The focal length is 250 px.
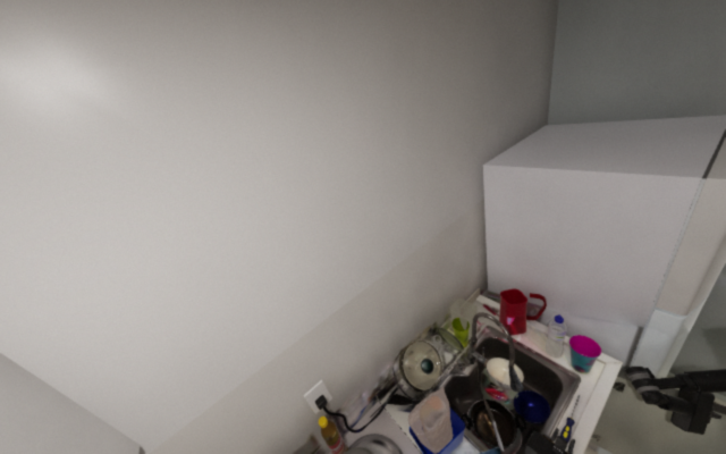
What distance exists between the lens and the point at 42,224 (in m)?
0.408

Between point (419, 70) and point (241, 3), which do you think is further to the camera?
point (419, 70)

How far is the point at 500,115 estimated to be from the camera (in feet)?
3.752

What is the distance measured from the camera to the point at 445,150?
97.0 cm

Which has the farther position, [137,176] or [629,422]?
[629,422]

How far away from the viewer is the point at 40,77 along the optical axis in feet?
1.219

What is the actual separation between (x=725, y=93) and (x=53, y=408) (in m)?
2.228

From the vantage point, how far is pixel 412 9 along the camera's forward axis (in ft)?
2.380

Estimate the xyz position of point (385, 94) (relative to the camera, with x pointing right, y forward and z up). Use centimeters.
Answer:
(6.6, 74.2, 39.5)

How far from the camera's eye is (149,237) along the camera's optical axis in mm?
494

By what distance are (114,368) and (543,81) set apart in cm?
198.2

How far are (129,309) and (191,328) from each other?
12.7 centimetres

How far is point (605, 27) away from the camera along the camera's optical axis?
3.712 feet

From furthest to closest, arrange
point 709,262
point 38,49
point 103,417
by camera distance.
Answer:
point 709,262, point 103,417, point 38,49

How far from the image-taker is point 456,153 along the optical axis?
101.8 centimetres

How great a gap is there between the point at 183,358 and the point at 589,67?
2.004 metres

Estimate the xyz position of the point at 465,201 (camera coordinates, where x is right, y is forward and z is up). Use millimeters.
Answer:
(474, 1145, 118)
